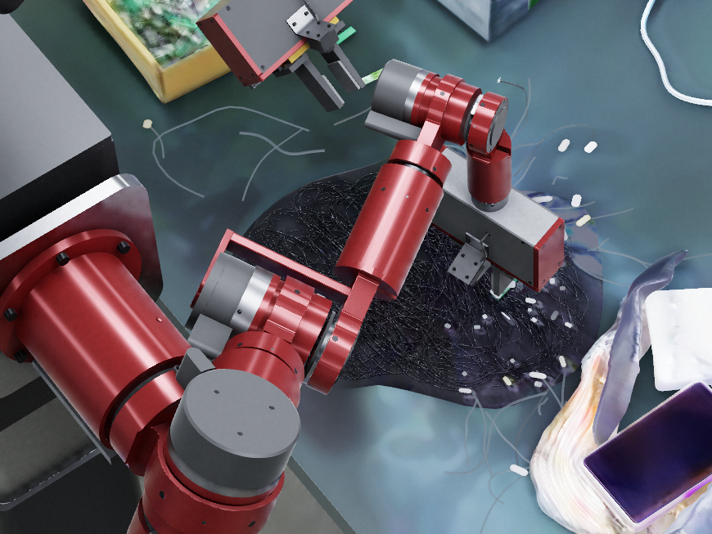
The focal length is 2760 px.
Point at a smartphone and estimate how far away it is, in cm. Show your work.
Position in the image: (678, 459)
Endpoints: (642, 416), (695, 492)
Apparent span = sqrt((695 - 642)^2 + (492 - 416)^2) = 93 px
Actual span ≈ 9.7 cm
Distance from the camera = focal length * actual span / apparent span = 2760 * 9.7 / 93 = 287.9 cm
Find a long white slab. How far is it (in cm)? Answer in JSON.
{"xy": [686, 331], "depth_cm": 281.2}
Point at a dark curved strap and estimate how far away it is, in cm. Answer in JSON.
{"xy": [639, 290], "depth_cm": 280.3}
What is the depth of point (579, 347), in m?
2.843
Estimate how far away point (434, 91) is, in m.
2.582
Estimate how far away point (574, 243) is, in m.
2.921
